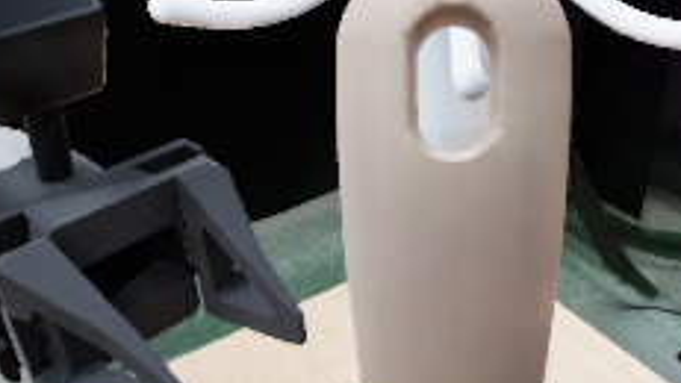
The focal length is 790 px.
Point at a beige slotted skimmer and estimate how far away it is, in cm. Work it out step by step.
Location: (434, 343)
Opposite edges: (347, 285), (557, 285)
Span in the image = 557 − 347 = 210 px
Physical span ≈ 2.4 cm
Distance from the camera = focal length × physical span ÷ span in the image = 790 × 2.4 ÷ 210 = 9.0 cm
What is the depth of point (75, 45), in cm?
27.2
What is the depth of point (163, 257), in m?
0.345
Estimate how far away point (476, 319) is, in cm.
9.1
